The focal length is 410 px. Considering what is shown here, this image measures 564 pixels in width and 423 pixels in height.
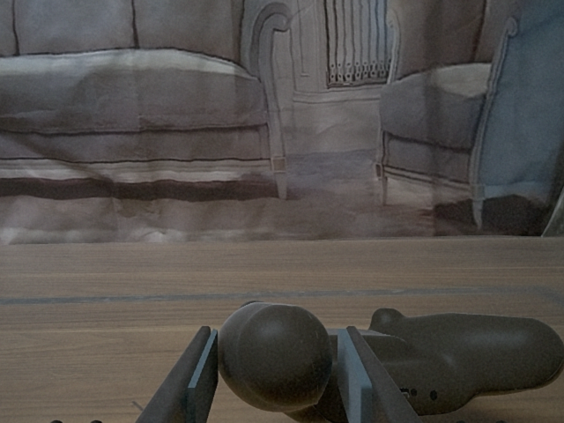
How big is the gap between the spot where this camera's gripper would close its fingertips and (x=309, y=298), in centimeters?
29.5

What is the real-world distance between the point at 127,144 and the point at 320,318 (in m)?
0.440

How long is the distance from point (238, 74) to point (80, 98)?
24.8cm

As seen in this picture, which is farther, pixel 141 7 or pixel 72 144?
pixel 72 144

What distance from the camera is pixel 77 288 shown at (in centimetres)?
48.9

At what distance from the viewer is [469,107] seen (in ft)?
2.271

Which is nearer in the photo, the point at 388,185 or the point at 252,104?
the point at 252,104

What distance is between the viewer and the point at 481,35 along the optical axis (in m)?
0.680

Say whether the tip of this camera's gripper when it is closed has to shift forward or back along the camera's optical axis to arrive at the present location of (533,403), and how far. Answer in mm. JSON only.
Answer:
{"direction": "forward", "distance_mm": 107}

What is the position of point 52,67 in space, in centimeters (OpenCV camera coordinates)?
(-35.3, -22.2, 62.0)

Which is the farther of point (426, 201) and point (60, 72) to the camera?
point (426, 201)

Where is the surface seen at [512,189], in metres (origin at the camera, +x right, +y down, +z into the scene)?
(0.387, -0.038, 0.687)

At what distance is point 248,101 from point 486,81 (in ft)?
1.320

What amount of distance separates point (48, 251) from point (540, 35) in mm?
863

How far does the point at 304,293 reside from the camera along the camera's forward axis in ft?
1.500

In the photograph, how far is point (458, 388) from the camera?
7.45 inches

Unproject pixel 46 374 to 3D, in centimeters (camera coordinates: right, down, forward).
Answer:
(-17.6, 12.2, 30.2)

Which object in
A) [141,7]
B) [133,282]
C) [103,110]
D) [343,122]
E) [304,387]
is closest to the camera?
[304,387]

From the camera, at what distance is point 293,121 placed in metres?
0.680

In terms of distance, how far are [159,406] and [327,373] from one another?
0.175 ft

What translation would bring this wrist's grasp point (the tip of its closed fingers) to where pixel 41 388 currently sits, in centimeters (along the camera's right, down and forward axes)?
(-16.8, 7.1, 13.2)

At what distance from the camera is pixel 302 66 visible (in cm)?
68.6

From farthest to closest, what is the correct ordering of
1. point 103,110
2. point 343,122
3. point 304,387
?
1. point 343,122
2. point 103,110
3. point 304,387

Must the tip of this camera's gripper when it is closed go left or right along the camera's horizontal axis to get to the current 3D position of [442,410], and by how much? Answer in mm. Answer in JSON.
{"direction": "right", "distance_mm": 74}

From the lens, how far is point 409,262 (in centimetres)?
57.2

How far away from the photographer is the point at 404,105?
67.2 cm

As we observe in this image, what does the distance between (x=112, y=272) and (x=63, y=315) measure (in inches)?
5.53
